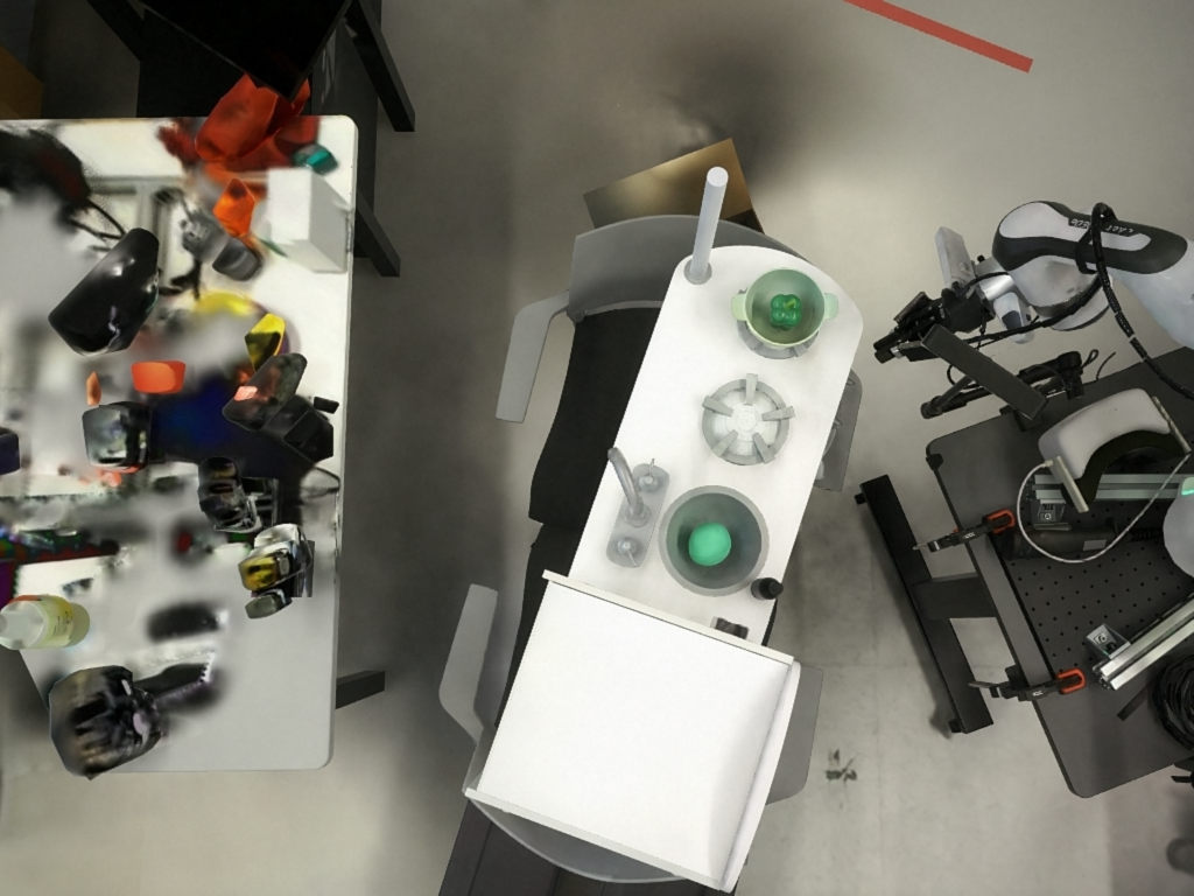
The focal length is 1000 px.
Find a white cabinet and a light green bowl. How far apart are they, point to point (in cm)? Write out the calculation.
White cabinet: pixel (778, 735), depth: about 104.5 cm
Light green bowl: pixel (789, 281), depth: about 150.5 cm
Gap across the image: about 55.7 cm
Depth gap = 150.5 - 104.5 = 46.0 cm
Distance = sqrt(gap across the image^2 + depth gap^2) = sqrt(55.7^2 + 46.0^2) = 72.2 cm
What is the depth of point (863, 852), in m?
2.26
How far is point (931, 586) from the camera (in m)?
2.12
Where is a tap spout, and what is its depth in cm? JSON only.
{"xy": [622, 466], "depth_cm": 135.5}
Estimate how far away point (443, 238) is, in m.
2.50
